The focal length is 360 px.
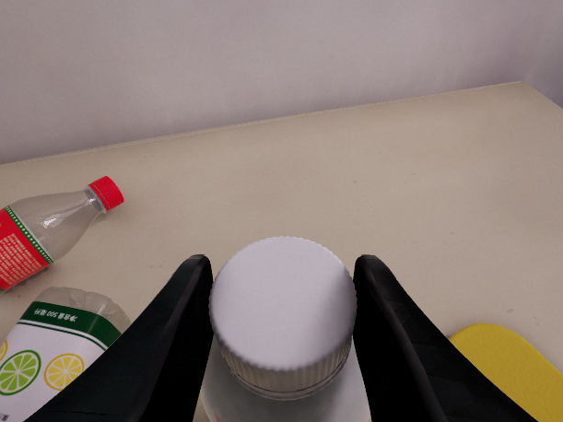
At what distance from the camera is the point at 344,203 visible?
37.6 centimetres

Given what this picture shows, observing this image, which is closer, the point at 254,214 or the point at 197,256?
the point at 197,256

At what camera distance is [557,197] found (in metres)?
0.380

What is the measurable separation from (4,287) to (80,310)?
109 mm

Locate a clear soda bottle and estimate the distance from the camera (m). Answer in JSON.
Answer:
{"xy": [15, 229], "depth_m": 0.283}

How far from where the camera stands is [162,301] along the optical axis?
7.6cm

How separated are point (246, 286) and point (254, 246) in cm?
1.3

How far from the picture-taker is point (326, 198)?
38.1 cm

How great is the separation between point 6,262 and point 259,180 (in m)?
0.235

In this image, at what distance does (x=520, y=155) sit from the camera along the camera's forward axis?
428 mm

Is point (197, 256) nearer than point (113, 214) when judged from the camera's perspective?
Yes

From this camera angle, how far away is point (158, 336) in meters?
0.068

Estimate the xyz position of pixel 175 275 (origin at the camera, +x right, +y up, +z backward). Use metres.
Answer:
(-0.025, -0.015, -0.085)

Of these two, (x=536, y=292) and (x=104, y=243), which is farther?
(x=104, y=243)

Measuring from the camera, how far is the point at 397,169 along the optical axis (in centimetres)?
41.2

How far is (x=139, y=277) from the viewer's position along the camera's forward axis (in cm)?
31.7

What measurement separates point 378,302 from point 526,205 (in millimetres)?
381

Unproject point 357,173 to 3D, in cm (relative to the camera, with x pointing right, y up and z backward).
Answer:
(8.6, 4.3, -40.7)
